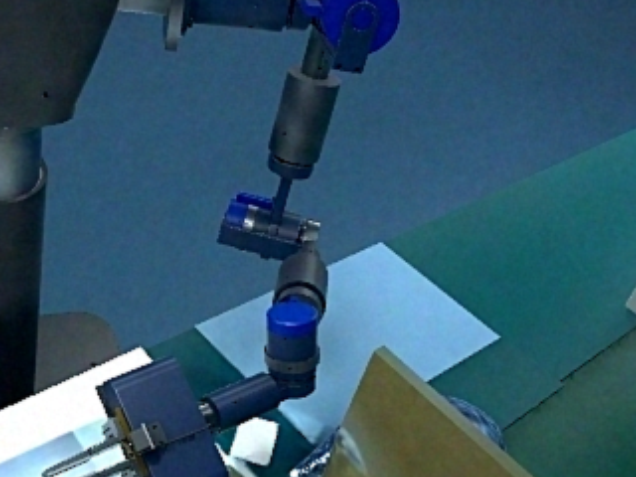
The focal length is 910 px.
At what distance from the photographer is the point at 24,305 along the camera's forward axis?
1.29 meters

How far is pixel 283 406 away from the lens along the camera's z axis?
130.0 centimetres

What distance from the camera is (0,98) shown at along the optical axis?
1.03m

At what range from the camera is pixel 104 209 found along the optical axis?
2765 mm

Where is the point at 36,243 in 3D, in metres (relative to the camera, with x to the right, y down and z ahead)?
(-0.396, 0.007, 1.248)

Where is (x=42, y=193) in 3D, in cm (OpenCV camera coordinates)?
(-37.5, -6.0, 120.8)

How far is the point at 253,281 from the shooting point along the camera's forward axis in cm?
267.0

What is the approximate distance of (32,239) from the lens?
1231mm

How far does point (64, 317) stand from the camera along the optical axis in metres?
1.81

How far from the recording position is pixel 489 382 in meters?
1.45

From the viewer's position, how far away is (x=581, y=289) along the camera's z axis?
170.3 centimetres
